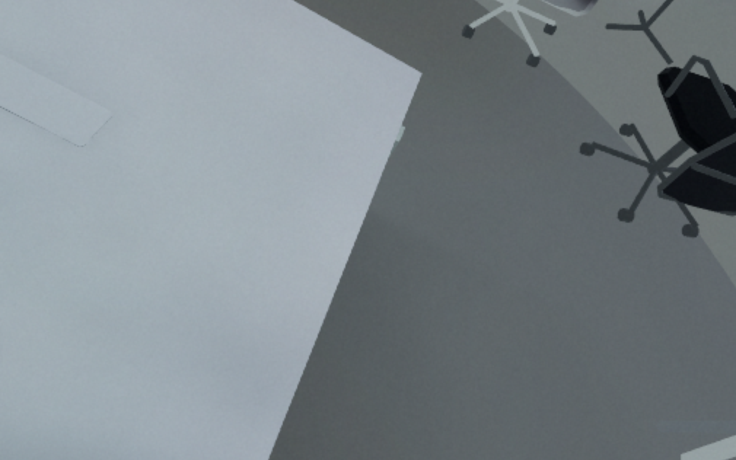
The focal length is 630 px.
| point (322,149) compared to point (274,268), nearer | point (274,268) |
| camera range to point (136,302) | 94 cm |
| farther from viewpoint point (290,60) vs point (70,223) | point (290,60) |
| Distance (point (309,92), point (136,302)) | 58 cm |
